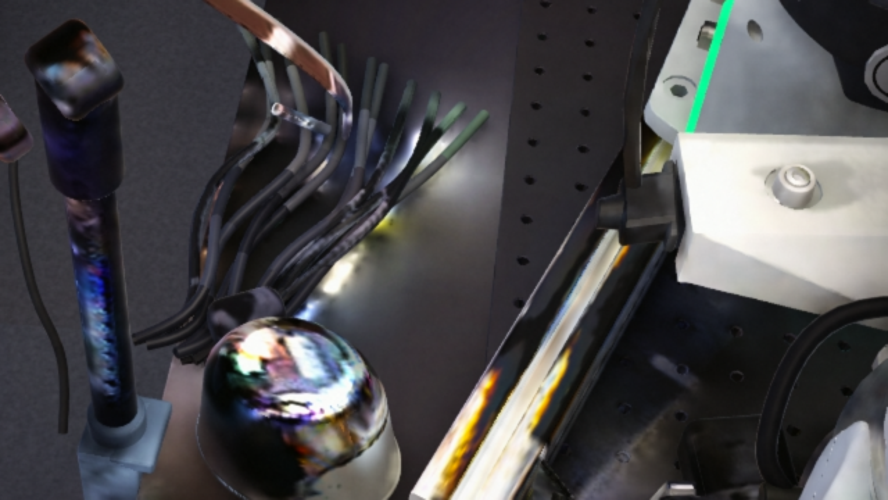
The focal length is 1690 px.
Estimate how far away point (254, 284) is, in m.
0.792
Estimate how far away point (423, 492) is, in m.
0.672
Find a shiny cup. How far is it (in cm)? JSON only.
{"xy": [258, 420], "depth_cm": 68.2}
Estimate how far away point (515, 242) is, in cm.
80.5
